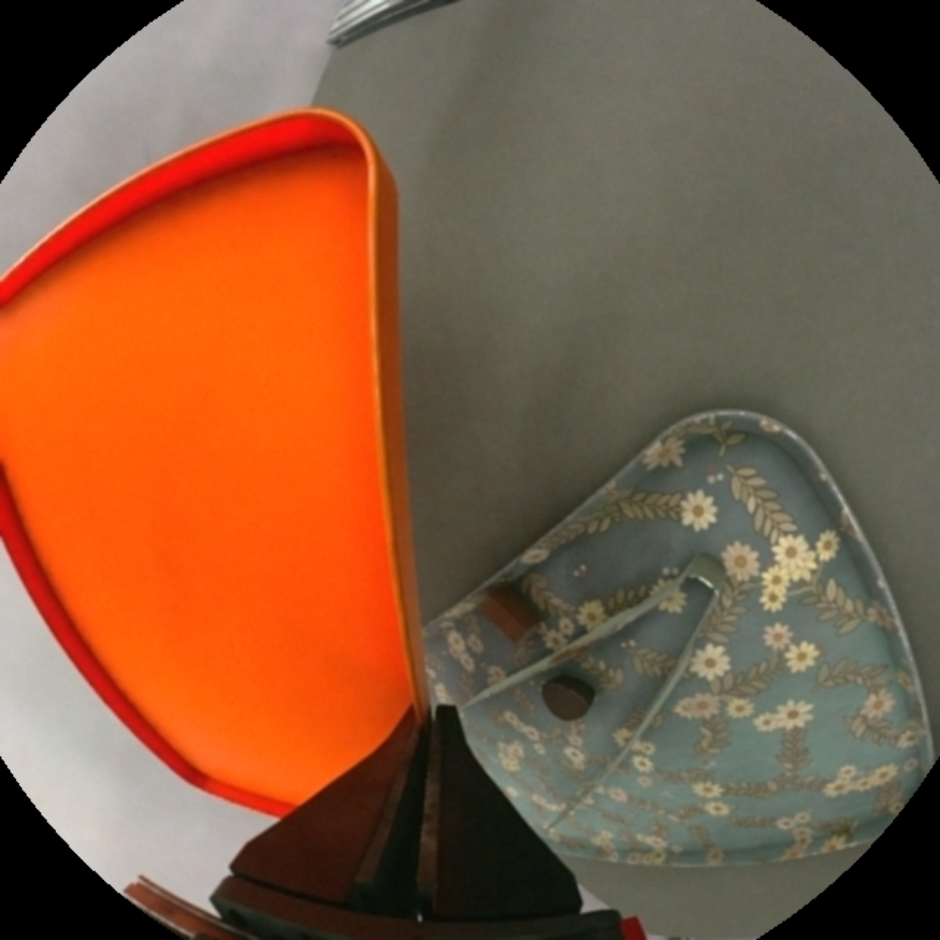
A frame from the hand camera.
To face the brown rectangular chocolate at pixel (510, 620) head-on, the hand should translate 3.6 centimeters to the right and 0.9 centimeters up.
For alignment with the dark brown chocolate at pixel (555, 692), the direction of travel is right.
The gripper's remaining advance to be level with the dark brown chocolate at pixel (555, 692) is 10.5 centimeters.
Ignoring sideways offset, the brown rectangular chocolate at pixel (510, 620) is ahead of the fingertips along the tool axis by 11.3 centimeters.
